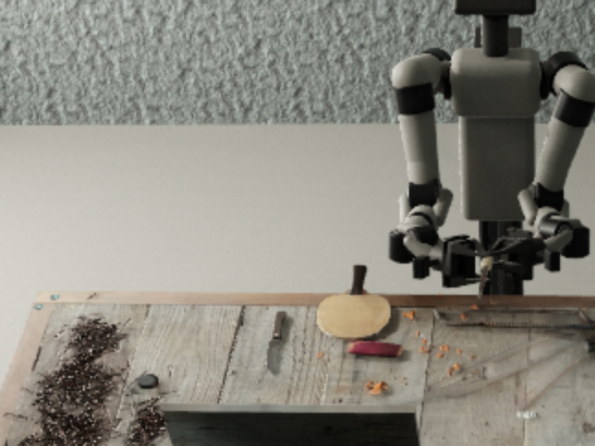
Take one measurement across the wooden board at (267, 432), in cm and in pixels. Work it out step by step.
Real size ~ 47.2 cm
Edge pixels: (167, 432), (420, 432)
Apparent size = 420 - 167 = 253 px
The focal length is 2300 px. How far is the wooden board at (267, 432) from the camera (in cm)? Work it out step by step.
Distance from the camera = focal length * real size / apparent size = 2300 * 47.2 / 253 = 429.1 cm
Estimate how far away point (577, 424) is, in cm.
445.8
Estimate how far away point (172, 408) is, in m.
4.219
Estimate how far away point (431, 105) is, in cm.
497.7
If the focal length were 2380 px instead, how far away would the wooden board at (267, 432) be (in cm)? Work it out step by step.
Distance from the camera = focal length * real size / apparent size = 2380 * 47.2 / 253 = 444.0 cm
